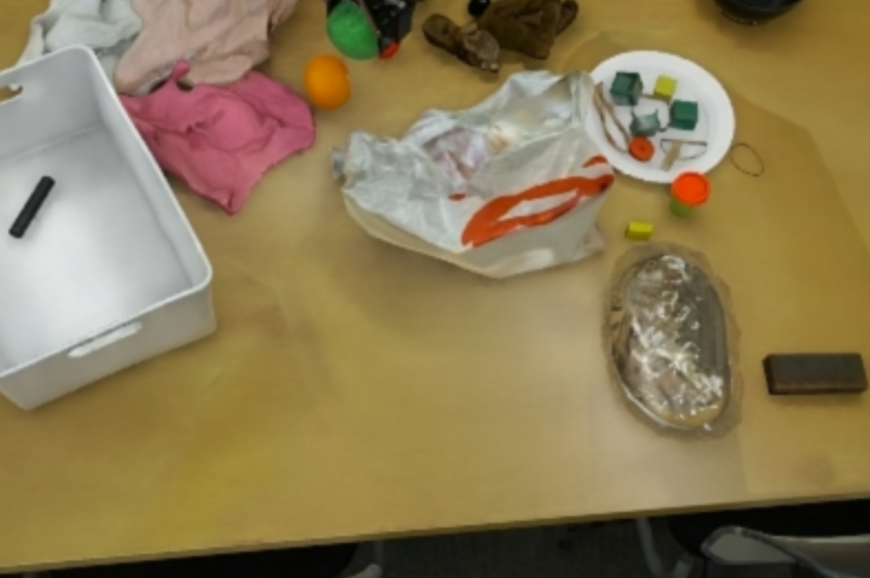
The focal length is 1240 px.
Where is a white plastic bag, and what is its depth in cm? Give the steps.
Location: (520, 190)
Edges: (349, 213), (602, 154)
Apparent size = sqrt((602 - 349)^2 + (213 - 154)^2) = 260 px
Actual size: about 33.7 cm
Depth = focal length * actual size / apparent size = 1240 * 33.7 / 260 = 160.7 cm
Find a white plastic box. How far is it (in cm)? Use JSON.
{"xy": [47, 336], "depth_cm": 155.2}
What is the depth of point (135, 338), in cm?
148.1
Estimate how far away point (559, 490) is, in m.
1.545
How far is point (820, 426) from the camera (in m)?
1.619
